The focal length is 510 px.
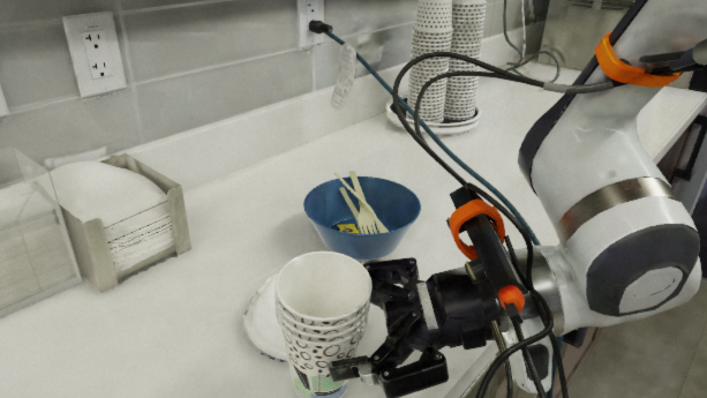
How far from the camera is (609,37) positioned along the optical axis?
393mm

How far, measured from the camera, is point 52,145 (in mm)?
736

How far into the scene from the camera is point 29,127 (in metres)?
0.705

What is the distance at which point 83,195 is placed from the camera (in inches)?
27.64

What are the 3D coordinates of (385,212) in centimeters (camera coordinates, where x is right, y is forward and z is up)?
(5.2, 83.4, -2.3)

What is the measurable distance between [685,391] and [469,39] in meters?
1.347

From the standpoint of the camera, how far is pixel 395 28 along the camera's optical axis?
1.260 metres

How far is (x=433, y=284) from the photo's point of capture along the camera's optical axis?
20.20 inches

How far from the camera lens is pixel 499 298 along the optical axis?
0.393m

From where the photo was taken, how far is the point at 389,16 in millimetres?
1228

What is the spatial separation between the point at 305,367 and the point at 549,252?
0.254 m

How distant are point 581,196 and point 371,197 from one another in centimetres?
45.4

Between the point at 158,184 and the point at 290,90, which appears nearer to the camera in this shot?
the point at 158,184

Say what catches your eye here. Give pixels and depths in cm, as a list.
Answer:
- round shallow tray [459,126]: 116.9 cm
- napkin holder [98,275]: 65.8 cm

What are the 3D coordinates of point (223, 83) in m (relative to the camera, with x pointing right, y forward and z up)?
(-0.236, 0.927, 0.209)

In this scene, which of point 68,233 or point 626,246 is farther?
point 68,233

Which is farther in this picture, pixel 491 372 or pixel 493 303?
pixel 493 303

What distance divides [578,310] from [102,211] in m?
0.592
